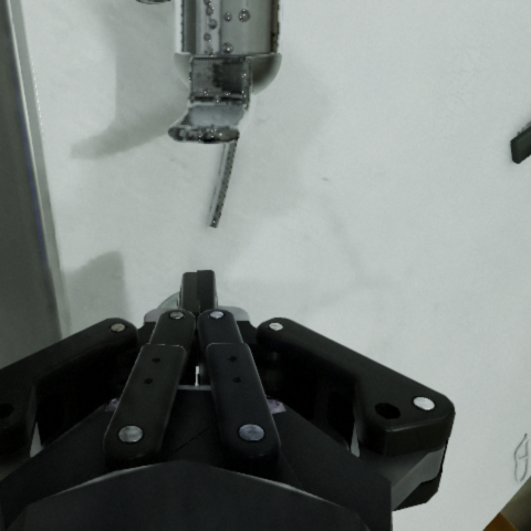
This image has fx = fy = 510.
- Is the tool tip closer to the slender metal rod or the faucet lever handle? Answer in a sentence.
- Given the slender metal rod and the faucet lever handle, the closer one to the gripper is the faucet lever handle.
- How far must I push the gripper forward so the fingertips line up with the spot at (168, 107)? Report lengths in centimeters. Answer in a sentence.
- Measured along the approach axis, the fingertips are short of the spot at (168, 107) by 9.4 cm.
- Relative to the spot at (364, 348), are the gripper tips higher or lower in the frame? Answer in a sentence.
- The gripper tips are higher in the frame.
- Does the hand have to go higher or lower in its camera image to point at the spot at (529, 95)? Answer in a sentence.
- In the wrist camera image, pointing straight at the spot at (529, 95) requires the gripper to move up.
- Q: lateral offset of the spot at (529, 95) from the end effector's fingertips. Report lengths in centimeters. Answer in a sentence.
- Measured sideways from the fingers, the position of the spot at (529, 95) is 28.7 cm to the right.
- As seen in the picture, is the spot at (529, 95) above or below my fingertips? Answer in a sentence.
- In the picture, the spot at (529, 95) is above the fingertips.
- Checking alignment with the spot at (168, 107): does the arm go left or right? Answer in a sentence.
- Relative to the end effector, the spot at (168, 107) falls on the left.
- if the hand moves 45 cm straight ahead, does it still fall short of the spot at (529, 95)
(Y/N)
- N.
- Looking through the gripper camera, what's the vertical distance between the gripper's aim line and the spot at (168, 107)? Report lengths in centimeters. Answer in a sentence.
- In the eye-in-hand camera, the up/down gap between the gripper's aim and the spot at (168, 107) is 6.1 cm up.
